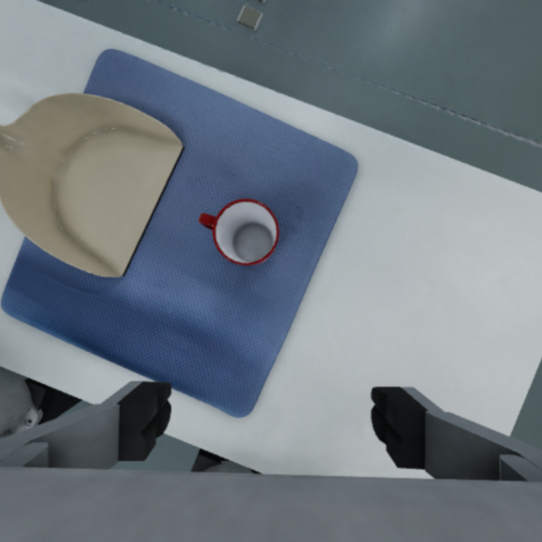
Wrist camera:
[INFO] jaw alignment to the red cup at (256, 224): 0.021 meters to the left / 0.122 meters up
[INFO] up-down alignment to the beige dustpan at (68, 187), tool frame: 0.179 meters up
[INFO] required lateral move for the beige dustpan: Left
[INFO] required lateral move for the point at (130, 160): Left
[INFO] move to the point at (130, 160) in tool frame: 0.207 meters to the left / 0.218 meters up / 0.222 meters forward
